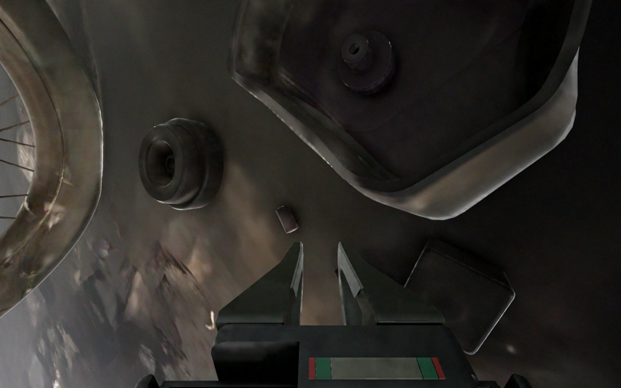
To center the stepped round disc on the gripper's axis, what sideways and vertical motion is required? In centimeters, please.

Right 2.8cm, up 10.4cm

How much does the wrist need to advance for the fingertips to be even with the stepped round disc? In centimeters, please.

9.0cm

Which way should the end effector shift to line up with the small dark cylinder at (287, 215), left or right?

Left

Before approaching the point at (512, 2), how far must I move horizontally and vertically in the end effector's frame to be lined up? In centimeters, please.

Right 12.9cm, up 13.5cm

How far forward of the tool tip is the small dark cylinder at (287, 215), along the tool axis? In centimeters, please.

10.5cm

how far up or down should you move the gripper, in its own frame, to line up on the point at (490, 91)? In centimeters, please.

Up 8.1cm

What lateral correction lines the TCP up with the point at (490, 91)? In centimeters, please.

Right 12.0cm

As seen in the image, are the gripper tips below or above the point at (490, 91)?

Below

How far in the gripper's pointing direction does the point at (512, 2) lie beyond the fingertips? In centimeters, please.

9.2cm

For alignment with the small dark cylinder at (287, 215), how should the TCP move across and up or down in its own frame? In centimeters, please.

Left 2.9cm, down 4.1cm

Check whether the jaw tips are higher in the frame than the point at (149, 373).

Yes

